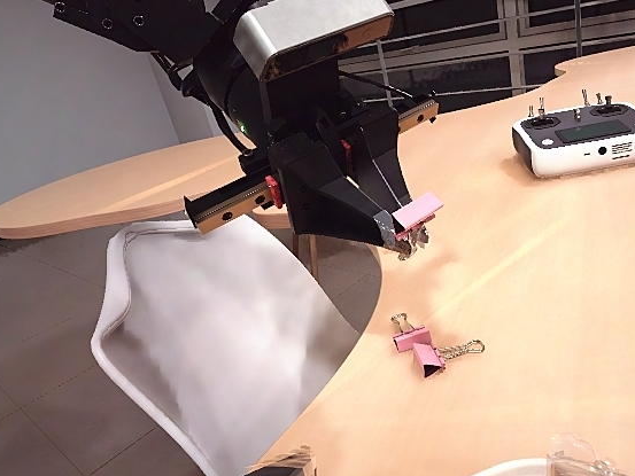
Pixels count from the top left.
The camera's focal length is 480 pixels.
Query: I need to know which of the surface at [531, 467] and the pink clips at [424, 356] is farther from the camera.
Result: The pink clips at [424, 356]
Query: Is the surface at [347, 345] or is the surface at [231, 165] the farther one from the camera?
Result: The surface at [231, 165]
Query: What's the 3D distance the pink clips at [424, 356] to the surface at [325, 2]?
Result: 21.8 cm
Query: Could you estimate how far the surface at [497, 143] is from the camera?
Result: 80.2 cm
Query: Estimate depth: the surface at [532, 389].
Result: 27.1 cm
